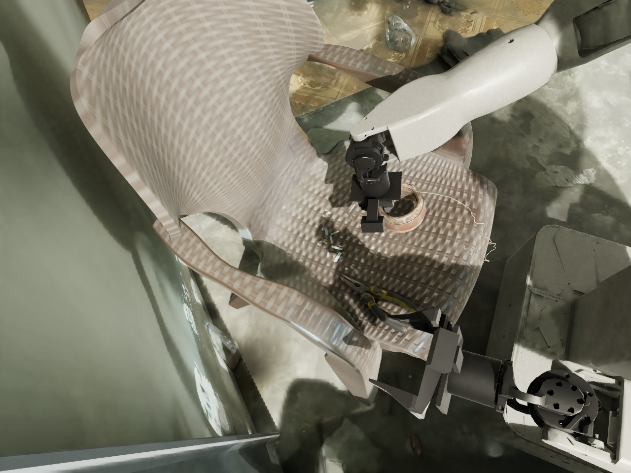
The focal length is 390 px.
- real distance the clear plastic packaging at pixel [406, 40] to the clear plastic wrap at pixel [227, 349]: 5 ft
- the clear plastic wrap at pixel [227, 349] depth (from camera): 3 ft
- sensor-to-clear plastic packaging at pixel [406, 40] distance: 5 ft
